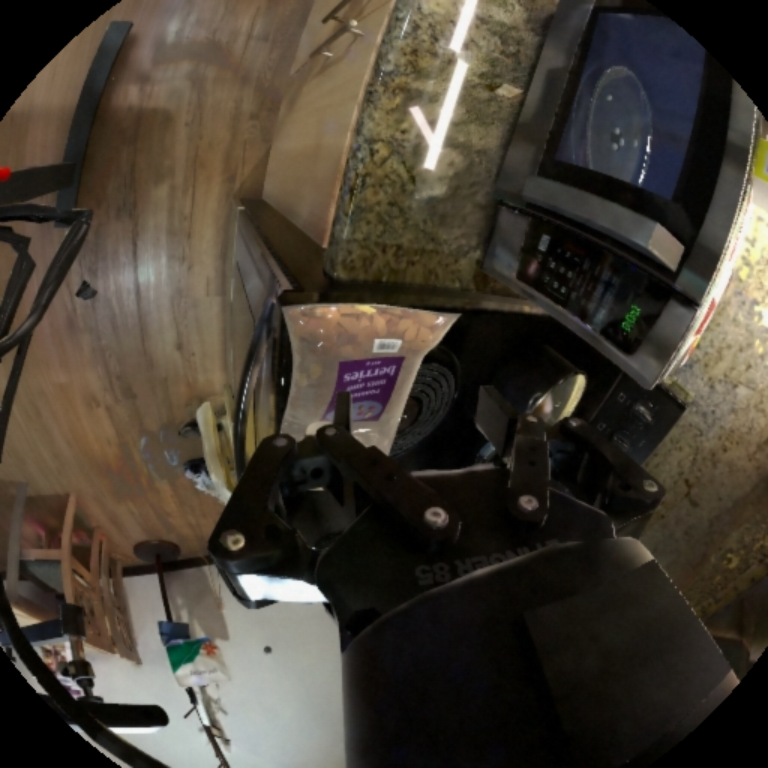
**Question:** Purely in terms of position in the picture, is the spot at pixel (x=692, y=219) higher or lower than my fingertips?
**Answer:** In the picture, the spot at pixel (x=692, y=219) appears higher than the fingertips.

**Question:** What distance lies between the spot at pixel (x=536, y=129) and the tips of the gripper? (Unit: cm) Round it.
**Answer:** 34 centimetres.

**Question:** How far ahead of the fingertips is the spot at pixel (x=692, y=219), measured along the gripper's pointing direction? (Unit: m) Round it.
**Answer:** 0.01 metres.

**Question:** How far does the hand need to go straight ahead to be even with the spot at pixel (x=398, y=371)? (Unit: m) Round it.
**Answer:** 0.13 metres.

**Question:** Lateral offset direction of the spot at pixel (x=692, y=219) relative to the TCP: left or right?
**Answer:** Right.

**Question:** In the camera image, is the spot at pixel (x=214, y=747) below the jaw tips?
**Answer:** Yes.

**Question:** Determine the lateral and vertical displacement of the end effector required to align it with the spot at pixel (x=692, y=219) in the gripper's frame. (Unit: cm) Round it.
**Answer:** Right 24 centimetres, up 14 centimetres.

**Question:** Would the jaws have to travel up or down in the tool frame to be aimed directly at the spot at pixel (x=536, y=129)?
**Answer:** Up.

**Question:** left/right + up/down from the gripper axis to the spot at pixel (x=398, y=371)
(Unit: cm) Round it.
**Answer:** Right 1 centimetre, down 3 centimetres.

